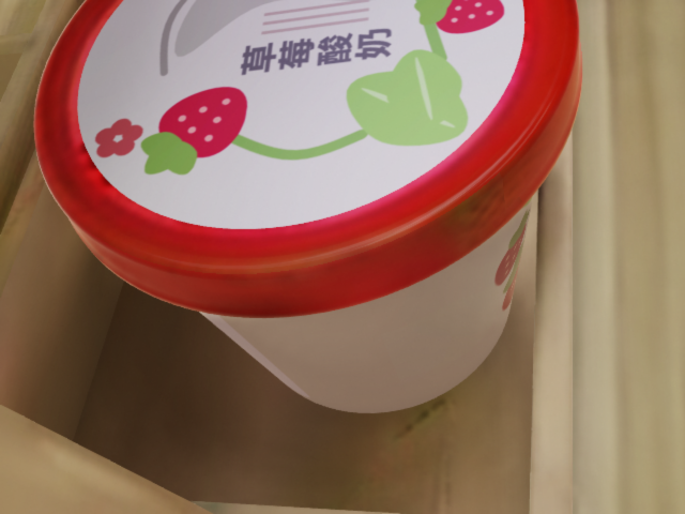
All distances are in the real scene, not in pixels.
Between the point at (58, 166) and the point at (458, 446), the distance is 11.0 cm.
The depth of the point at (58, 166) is 15.0 cm.
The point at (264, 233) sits 13.2 cm from the camera.
